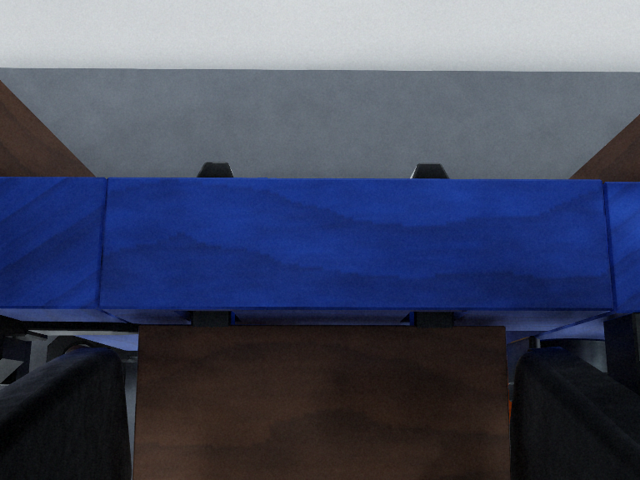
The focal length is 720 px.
Measured in 3D, the distance from point x=477, y=77 to point x=485, y=225 is 105 mm.
The depth of point x=190, y=140 is 178 mm.
Comparing point x=485, y=225 and point x=477, y=77, the smaller distance from the camera belongs to point x=485, y=225.
